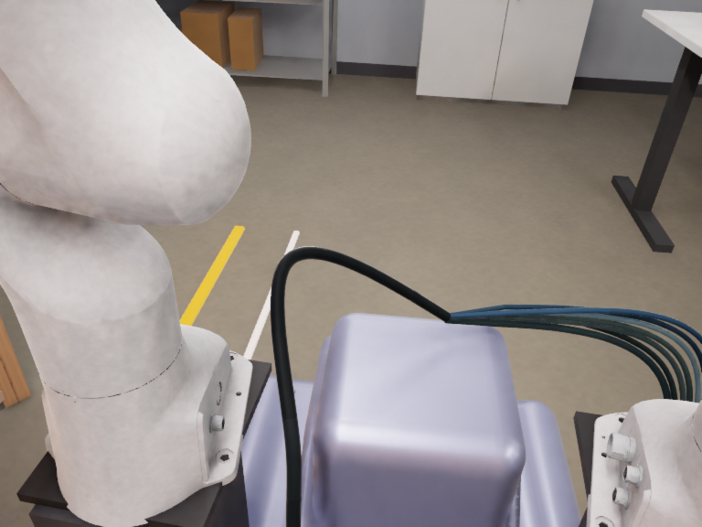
Please report the distance between the lens and point (314, 249).
Answer:
53.3 centimeters
How far back from the lens is point (593, 474)?
Answer:
54.8 centimeters
What's the depth of point (638, 512) in this frame?
Answer:
45.5 centimeters
What's the depth to point (58, 112)?
Answer:
29.1 centimeters
Need the closer of point (73, 171) and point (90, 409) to the camera.
Answer:
Point (73, 171)
So is point (343, 319) further from the camera than 120 centimeters, would you say? (Y/N)
Answer:
N
